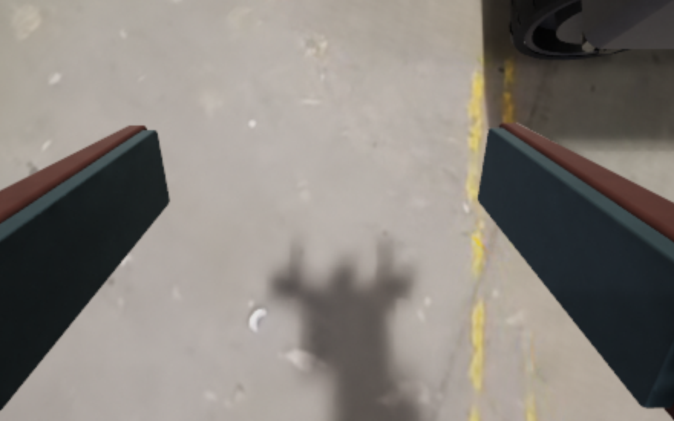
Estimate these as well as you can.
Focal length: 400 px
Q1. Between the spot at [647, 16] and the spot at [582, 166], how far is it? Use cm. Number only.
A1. 21.7

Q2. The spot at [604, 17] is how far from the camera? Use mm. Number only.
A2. 236

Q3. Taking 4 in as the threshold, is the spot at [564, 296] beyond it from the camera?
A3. no

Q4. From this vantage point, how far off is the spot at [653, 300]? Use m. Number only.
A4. 0.049

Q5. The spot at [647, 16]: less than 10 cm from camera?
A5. no

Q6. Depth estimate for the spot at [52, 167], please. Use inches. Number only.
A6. 2.7

